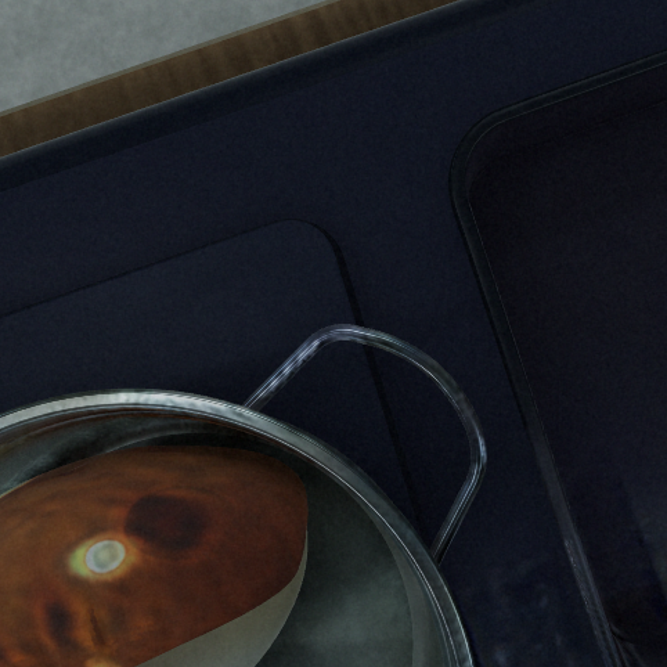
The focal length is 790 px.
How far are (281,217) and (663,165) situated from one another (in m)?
0.092

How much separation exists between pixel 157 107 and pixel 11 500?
85mm

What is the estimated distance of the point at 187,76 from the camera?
208 millimetres

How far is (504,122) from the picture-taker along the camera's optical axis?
152 mm

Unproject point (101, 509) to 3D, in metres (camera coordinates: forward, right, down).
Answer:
(0.114, -0.030, 0.024)

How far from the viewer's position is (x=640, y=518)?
0.599ft

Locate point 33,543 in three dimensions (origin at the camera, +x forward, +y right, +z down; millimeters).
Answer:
(112, -38, 27)

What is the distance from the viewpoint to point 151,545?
0.110 metres

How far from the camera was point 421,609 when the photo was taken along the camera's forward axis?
0.146 metres

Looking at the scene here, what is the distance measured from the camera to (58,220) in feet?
0.551

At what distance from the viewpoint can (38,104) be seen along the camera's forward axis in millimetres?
214

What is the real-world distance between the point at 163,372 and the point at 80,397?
4.3 centimetres

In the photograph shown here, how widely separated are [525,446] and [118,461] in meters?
0.077

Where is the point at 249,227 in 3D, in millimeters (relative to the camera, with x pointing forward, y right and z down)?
(162, -16, -21)

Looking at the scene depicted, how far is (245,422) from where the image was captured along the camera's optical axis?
117 mm

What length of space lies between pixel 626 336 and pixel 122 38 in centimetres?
85.1

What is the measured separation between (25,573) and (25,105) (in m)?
0.143

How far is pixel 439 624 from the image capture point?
0.395 feet
